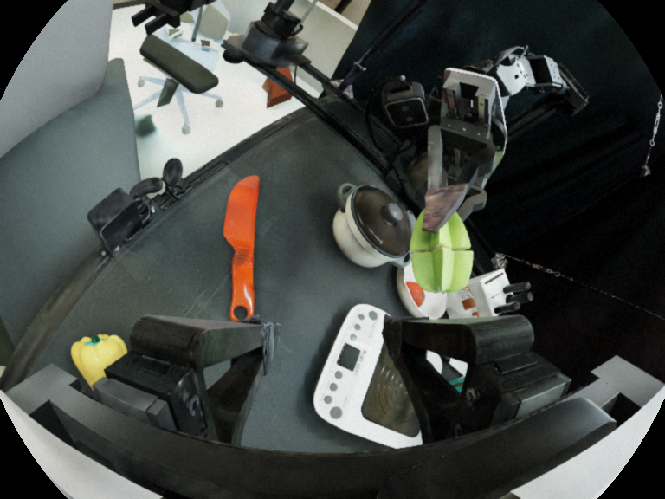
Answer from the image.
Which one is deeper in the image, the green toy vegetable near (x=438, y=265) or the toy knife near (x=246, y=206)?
The toy knife.
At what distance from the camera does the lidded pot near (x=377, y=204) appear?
0.334 metres.
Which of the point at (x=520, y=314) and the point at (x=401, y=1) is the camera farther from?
The point at (x=520, y=314).
